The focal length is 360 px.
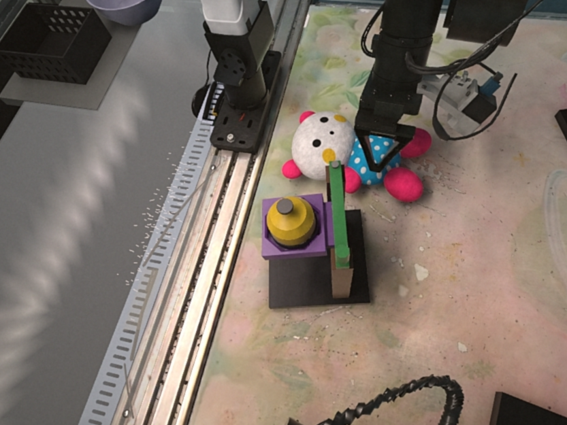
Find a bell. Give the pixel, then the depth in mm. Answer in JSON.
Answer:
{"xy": [294, 222], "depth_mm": 349}

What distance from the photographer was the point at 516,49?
0.597 meters

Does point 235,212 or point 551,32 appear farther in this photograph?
point 551,32

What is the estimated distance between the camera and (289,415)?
0.412 metres

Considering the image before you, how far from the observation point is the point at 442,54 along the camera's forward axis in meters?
0.612

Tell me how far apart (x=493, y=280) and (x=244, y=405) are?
345 millimetres

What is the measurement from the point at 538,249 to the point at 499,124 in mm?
201

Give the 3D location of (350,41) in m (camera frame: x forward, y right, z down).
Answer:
(0.652, 0.119, -0.301)

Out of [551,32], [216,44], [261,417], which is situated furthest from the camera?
[551,32]

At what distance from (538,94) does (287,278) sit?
1.575 ft

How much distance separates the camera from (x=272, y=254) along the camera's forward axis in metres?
0.371

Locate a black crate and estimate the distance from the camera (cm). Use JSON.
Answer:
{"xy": [52, 53], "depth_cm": 73.3}

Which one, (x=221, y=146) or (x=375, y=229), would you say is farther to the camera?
(x=221, y=146)

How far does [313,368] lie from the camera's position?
0.431 m

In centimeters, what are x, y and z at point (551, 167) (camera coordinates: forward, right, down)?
(50.0, 37.8, -6.3)

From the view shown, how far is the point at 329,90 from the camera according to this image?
61.1 cm

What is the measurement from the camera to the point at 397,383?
0.411 metres

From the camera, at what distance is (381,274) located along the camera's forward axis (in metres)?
0.468

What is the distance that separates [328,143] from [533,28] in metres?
0.439
